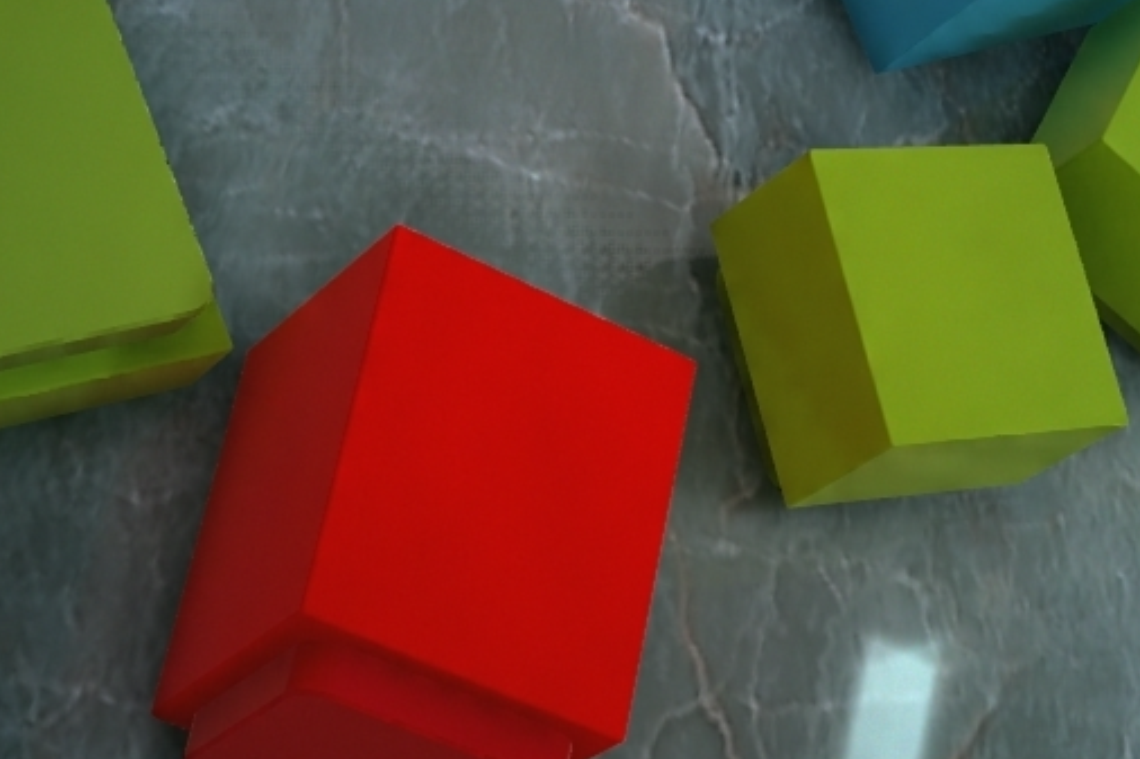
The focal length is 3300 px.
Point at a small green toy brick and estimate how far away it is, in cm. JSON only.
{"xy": [929, 381], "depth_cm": 32.6}
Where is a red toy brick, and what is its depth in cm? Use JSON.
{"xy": [424, 665], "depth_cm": 27.6}
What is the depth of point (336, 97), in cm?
32.9
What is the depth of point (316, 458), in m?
0.283
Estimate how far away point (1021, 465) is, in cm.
34.5
